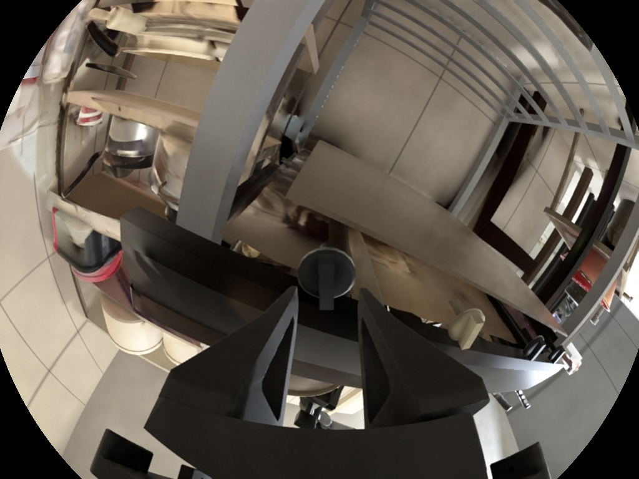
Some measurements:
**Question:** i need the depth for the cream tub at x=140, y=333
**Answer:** 0.752m from the camera.

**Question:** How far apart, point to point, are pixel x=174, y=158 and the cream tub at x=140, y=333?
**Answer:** Straight line: 0.820m.

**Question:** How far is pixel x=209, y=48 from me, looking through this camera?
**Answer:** 0.365m or so.

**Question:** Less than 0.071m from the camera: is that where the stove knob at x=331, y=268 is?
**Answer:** No.

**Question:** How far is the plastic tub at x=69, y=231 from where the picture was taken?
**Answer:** Around 0.471m.

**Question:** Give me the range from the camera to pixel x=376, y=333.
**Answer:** Depth: 0.073m.

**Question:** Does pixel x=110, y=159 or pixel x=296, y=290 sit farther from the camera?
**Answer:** I think pixel x=110, y=159.

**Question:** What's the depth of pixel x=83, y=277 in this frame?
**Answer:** 0.591m or so.

